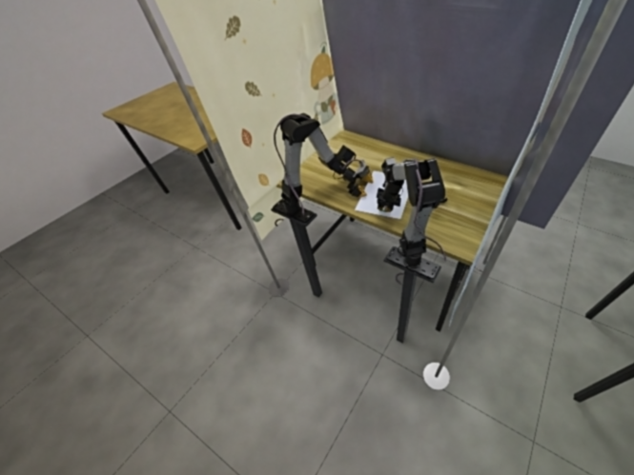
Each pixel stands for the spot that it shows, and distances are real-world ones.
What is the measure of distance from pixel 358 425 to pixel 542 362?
3.393 ft

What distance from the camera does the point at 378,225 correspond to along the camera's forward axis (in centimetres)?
128.2

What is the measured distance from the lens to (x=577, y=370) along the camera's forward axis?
1.359m

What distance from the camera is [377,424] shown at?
1.413 m

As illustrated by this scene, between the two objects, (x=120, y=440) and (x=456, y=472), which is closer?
(x=456, y=472)

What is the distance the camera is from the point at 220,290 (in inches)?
83.34

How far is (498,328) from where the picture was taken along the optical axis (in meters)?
1.583

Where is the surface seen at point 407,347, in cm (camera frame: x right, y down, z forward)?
(52.9, 63.3, 162.0)

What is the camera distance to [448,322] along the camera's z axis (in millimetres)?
1668

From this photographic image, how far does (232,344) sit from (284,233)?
0.877m

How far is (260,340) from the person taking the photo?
71.87 inches

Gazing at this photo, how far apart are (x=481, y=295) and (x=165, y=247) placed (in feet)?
7.509

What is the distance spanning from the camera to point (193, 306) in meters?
2.069

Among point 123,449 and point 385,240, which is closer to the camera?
point 123,449

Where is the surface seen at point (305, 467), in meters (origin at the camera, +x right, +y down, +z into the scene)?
(-0.034, 1.054, 1.367)

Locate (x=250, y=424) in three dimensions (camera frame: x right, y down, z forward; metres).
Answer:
(-0.306, 0.931, 1.539)

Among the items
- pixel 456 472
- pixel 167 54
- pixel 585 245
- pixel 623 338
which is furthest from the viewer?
pixel 585 245

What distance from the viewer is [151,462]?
1525 mm

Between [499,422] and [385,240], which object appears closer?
[499,422]

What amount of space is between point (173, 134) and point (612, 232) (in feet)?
10.117

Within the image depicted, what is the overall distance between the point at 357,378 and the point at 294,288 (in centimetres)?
70.6

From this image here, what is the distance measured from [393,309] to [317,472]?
88.8cm

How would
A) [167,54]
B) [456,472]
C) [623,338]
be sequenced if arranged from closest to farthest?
1. [167,54]
2. [456,472]
3. [623,338]
